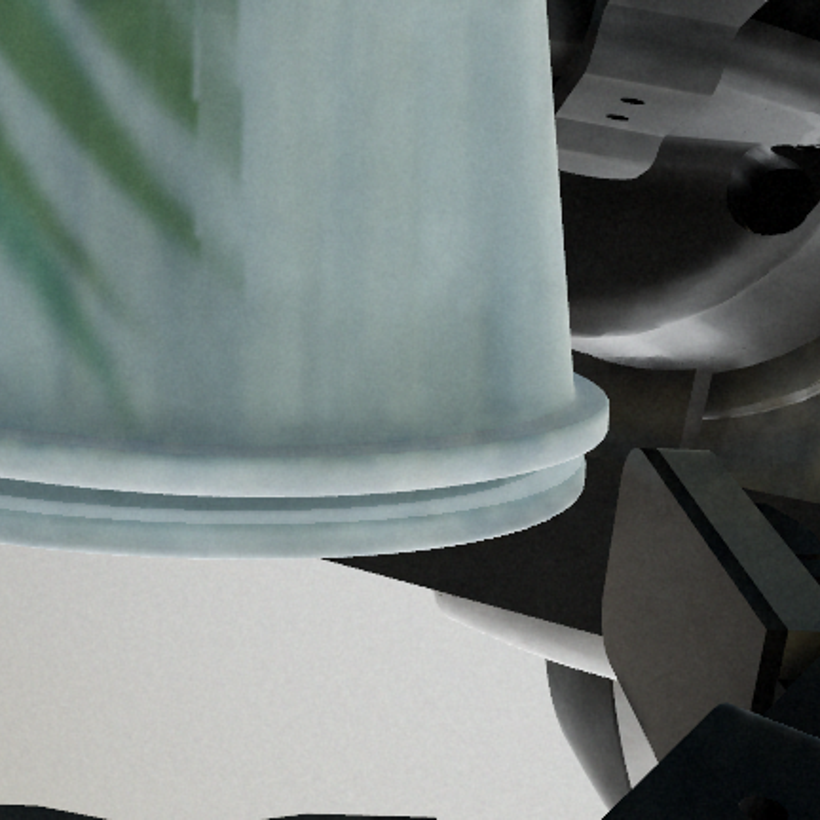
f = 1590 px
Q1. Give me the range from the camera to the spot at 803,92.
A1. 17.0 cm

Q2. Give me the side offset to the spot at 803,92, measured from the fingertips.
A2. Right: 6.8 cm

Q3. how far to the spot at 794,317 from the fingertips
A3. 11.2 cm

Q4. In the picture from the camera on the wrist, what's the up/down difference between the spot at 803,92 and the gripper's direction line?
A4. Up: 3.5 cm

